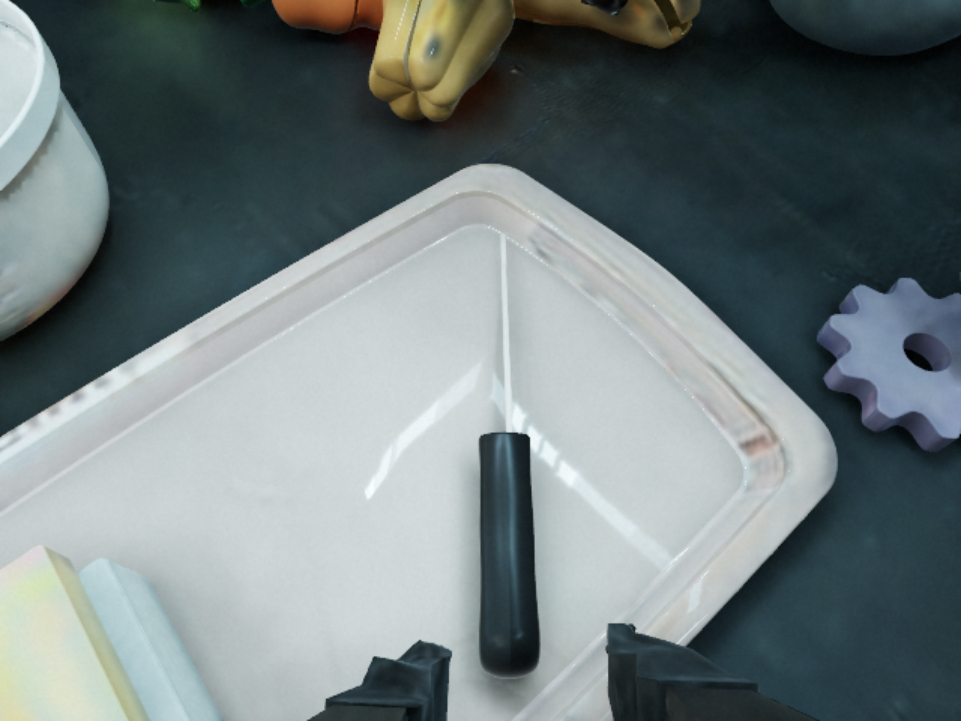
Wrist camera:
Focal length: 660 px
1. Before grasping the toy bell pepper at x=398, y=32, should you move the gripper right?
nope
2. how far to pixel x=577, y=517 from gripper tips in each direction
17 millimeters to the right, 2 millimeters up and 51 millimeters forward to get there.
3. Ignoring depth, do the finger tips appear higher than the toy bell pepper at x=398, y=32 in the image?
Nope.
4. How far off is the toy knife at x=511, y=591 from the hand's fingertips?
Estimated at 22 millimeters.
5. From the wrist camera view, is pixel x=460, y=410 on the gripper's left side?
yep
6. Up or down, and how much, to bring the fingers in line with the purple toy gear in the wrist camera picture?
Nudge it 31 millimeters up.
